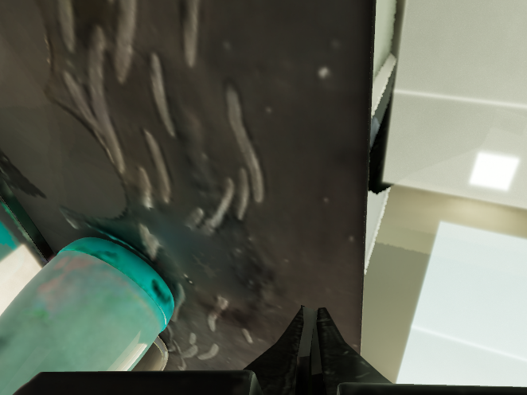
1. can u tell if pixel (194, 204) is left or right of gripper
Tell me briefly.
Left, that's it.
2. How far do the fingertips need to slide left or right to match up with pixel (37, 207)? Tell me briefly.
0.184 meters to the left or so.
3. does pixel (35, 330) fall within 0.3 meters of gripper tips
Yes.
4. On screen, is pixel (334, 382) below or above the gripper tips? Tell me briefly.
Pixel (334, 382) appears below the gripper tips in the shot.
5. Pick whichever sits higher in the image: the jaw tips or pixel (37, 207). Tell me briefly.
Pixel (37, 207) is higher in the image.
